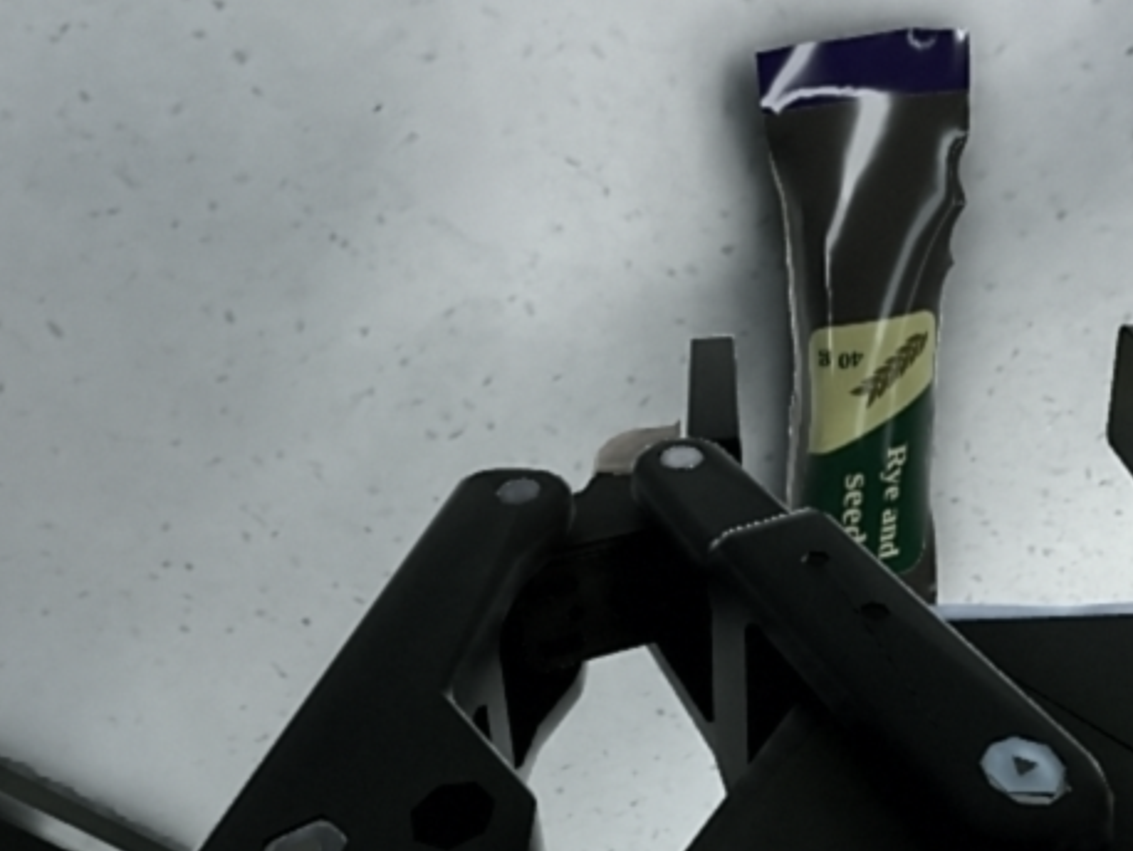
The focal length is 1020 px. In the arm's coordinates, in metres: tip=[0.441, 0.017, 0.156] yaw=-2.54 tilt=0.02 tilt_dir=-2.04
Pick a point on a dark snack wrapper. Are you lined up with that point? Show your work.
Dark snack wrapper: pixel (884, 171)
Going straight down, the gripper lands at: (859, 260)
Offset right in the picture ≈ 0.005 m
Offset up in the picture ≈ 0.018 m
Picture right, in the arm's axes = (cos(yaw), sin(yaw)) = (cos(-2.54), sin(-2.54)) = (-0.824, -0.566)
Picture up, in the arm's axes = (-sin(yaw), cos(yaw)) = (0.566, -0.824)
Move = offset right × picture right + offset up × picture up = 0.005 × (-0.824, -0.566) + 0.018 × (0.566, -0.824) = (0.006, -0.018) m
Target = tip + move = (0.441, 0.017) + (0.006, -0.018) = (0.447, -0.001) m
Length of the move = √(0.006² + (-0.018)²) = 0.019 m
Lined up (within 0.02 m)? 0.019 < 0.02, so yes
